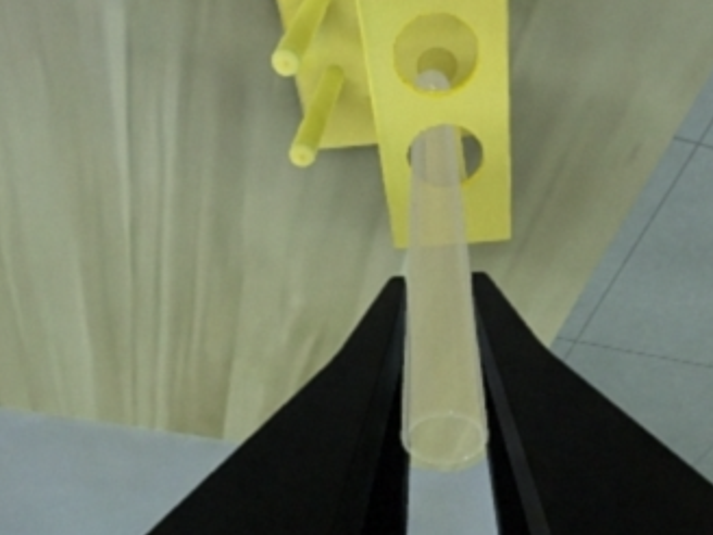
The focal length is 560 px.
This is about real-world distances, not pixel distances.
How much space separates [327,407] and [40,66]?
241 millimetres

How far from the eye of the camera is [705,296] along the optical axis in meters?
1.281

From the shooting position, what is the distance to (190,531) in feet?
0.182

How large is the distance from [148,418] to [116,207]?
0.574ft

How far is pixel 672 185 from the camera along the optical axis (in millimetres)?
1083

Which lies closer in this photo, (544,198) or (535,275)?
(544,198)

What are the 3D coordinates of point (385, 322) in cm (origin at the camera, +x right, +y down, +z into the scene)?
(0.5, 0.8, 9.2)

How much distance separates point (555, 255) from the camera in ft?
0.956

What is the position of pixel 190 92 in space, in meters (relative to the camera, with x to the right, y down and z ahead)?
(-0.072, -0.079, 0.247)

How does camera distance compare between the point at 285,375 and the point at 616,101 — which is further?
the point at 285,375

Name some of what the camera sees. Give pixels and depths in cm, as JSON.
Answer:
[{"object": "translucent test tube", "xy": [444, 342], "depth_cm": 9.7}]

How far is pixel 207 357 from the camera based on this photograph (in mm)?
367

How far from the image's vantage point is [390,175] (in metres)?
0.166

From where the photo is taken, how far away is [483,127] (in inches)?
5.98

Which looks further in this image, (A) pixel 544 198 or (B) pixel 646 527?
(A) pixel 544 198

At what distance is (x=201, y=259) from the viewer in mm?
313

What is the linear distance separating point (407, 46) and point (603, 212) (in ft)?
0.441

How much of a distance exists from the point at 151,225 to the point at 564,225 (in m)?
0.212
